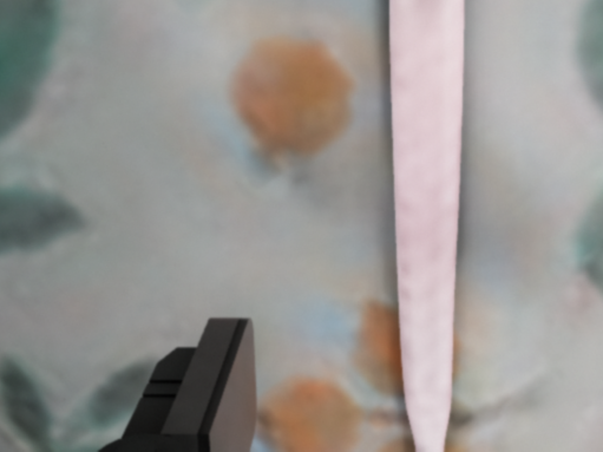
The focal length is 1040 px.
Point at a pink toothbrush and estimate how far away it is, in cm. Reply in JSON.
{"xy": [418, 198], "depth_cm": 20.0}
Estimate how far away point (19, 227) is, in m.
0.21
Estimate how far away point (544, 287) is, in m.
0.21
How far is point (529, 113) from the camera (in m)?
0.20
